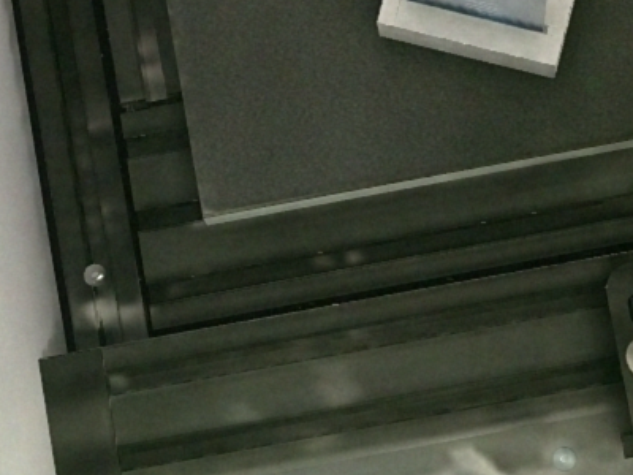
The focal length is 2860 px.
Distance, the spot at (209, 0) to the spot at (266, 471)?
A. 185 mm
B. 325 mm
A. 185 mm

Estimate the camera's range to the spot at (231, 53).
A. 362 mm
B. 206 mm
C. 1114 mm
D. 635 mm
C. 1114 mm

depth of the spot at (266, 471)
A. 1941 mm
B. 1088 mm
C. 6180 mm
D. 3463 mm
B. 1088 mm

Now find how far the spot at (572, 21) is from the spot at (231, 53).
A. 68 mm
B. 258 mm
C. 133 mm
C. 133 mm

Give an estimate of the distance between the spot at (568, 3) and the spot at (337, 325).
A. 244 mm
B. 151 mm
C. 93 mm
D. 395 mm
B. 151 mm

